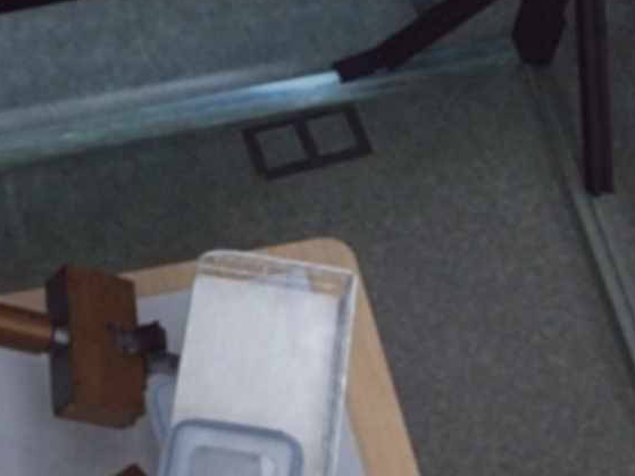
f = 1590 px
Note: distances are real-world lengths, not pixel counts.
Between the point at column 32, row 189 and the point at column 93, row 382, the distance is 1.0m.
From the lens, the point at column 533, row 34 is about 2.6m away.
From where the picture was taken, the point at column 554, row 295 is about 2.5m away.
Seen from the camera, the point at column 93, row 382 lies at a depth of 1.6m.
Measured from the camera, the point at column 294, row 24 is 2.7m away.
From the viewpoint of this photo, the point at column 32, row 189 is 2.5m away.
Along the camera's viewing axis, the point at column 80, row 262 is 2.5m out.
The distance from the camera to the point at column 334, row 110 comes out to 2.6m.
